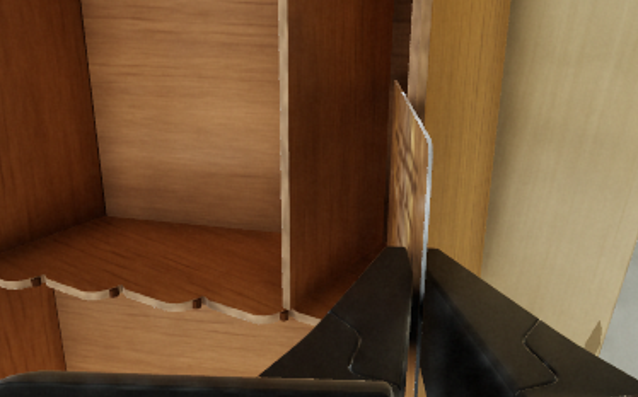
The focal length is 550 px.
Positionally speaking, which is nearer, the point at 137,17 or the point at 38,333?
the point at 137,17

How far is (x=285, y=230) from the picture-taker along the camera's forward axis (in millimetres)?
136

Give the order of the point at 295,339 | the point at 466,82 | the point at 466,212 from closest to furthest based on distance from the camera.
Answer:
1. the point at 466,82
2. the point at 466,212
3. the point at 295,339

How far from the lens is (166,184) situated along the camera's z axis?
18.9 cm

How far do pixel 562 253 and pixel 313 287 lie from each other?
0.276 ft

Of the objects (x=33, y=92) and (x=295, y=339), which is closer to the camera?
(x=33, y=92)

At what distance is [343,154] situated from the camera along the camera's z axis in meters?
0.148

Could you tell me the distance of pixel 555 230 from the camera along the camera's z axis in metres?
0.175

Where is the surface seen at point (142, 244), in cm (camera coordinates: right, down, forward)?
(-5.5, 1.4, 17.8)

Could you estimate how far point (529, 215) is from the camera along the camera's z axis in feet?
0.587

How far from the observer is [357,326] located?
0.232 feet

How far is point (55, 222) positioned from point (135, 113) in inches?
1.71

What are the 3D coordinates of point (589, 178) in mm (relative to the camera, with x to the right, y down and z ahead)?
(82, -6, 164)

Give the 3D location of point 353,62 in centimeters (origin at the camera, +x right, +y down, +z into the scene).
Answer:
(0.9, -3.6, 14.2)

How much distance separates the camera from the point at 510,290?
19.1 cm

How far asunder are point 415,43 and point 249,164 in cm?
7.5

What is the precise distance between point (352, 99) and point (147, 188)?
84 mm

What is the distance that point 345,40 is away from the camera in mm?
136

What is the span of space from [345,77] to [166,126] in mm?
70

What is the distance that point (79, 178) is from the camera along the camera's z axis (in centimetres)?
18.7

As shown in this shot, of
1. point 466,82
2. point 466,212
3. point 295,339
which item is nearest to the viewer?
point 466,82

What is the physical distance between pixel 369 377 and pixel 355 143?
0.099 meters

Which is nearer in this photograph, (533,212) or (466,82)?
(466,82)
